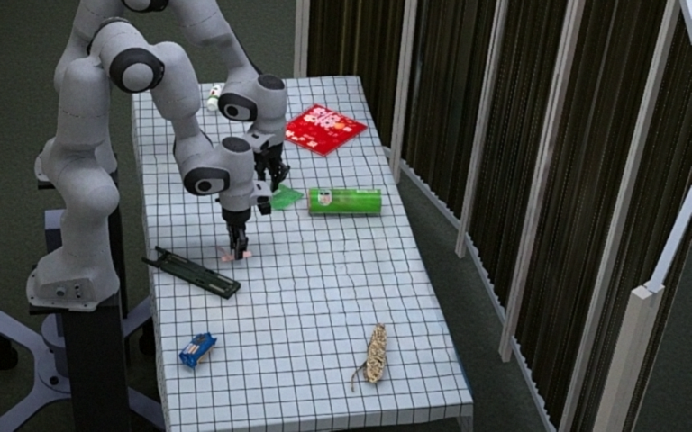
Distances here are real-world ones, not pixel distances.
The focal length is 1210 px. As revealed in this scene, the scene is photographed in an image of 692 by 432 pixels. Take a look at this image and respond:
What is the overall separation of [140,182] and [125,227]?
85.4 cm

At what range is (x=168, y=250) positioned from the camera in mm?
3129

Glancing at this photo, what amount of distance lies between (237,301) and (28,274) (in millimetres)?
1360

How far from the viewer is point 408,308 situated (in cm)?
301.0

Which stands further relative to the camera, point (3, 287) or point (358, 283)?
point (3, 287)

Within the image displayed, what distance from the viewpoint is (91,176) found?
2710 millimetres

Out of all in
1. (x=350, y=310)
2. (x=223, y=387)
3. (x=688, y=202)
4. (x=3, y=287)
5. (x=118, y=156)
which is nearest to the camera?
(x=688, y=202)

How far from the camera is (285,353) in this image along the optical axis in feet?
9.392

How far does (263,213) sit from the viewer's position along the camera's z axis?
3.004 metres

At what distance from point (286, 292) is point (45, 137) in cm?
203.6

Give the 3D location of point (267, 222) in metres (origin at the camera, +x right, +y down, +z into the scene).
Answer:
(-0.211, 0.018, 3.241)

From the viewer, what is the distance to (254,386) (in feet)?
9.099

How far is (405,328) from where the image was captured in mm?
2951

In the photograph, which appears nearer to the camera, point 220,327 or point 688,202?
point 688,202

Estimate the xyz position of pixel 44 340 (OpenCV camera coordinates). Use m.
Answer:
(-0.839, 0.347, 3.366)

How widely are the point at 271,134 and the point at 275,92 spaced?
0.413 ft

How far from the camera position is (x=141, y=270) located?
13.586 ft
